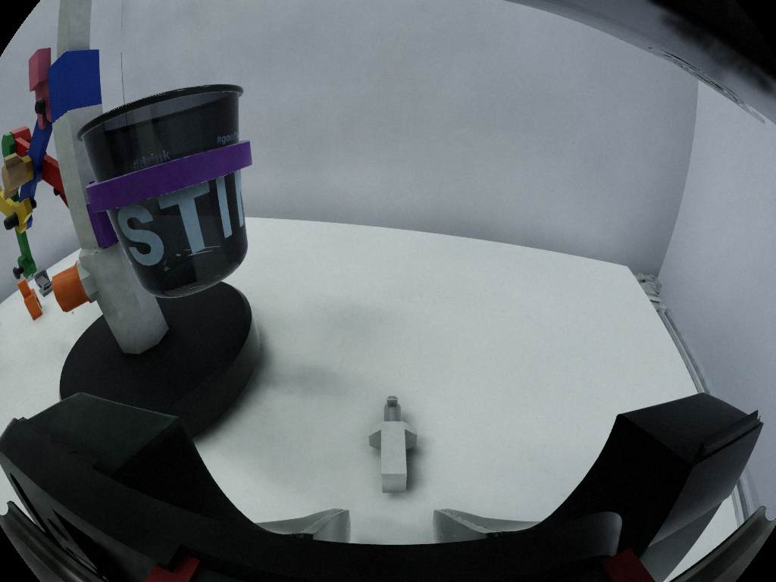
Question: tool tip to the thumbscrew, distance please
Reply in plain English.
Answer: Distance from the fingertips to the thumbscrew: 0.234 metres.

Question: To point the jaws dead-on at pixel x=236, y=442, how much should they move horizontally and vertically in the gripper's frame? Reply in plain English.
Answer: To center pixel x=236, y=442 on the tool axis, the gripper moves 0.097 metres left and 0.014 metres down.

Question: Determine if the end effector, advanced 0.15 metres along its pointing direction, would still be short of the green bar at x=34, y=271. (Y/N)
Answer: N

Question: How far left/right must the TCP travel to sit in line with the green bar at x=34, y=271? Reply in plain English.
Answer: I need to move sideways to line up with the green bar at x=34, y=271, and the move is 0.394 metres left.

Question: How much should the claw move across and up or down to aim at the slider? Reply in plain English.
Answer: In the plane at right angles to the fingers, the tool must move to align with the slider by 0.186 metres left and 0.205 metres up.

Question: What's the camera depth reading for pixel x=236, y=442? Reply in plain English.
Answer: Pixel x=236, y=442 appears at a camera distance of 0.162 metres.

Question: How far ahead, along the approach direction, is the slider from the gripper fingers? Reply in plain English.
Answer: The slider lies ahead of the gripper tips, along the gripper axis, by 0.028 metres.

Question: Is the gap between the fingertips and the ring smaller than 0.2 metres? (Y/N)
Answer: Y

